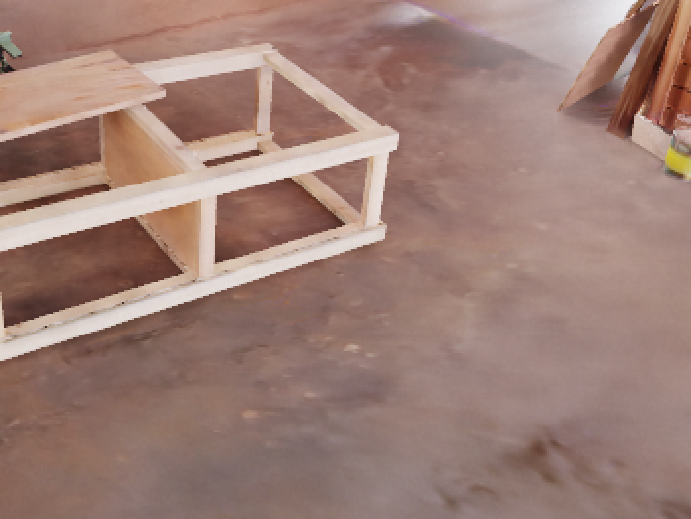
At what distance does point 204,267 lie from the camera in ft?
6.796

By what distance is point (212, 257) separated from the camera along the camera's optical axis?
6.788 ft

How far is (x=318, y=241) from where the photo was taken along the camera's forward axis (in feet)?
7.342

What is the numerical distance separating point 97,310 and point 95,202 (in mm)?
264

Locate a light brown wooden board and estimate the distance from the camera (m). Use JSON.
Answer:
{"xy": [74, 89], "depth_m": 2.167}

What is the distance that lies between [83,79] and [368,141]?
704mm

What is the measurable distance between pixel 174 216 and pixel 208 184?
0.215 metres

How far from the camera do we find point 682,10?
2.722 metres

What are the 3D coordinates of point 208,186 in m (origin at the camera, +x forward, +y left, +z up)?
(1.932, 0.287, 0.154)

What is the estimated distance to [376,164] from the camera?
221.3cm

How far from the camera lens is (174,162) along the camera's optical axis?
2.032m

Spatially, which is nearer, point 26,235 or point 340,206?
point 26,235

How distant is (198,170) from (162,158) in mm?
173

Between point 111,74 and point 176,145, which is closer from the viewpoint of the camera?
point 176,145

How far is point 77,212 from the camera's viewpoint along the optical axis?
1.784 metres

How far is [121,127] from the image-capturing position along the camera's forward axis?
2246 millimetres

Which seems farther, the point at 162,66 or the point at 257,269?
the point at 162,66

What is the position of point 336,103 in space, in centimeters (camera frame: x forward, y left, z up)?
(229.2, 2.3, 39.3)
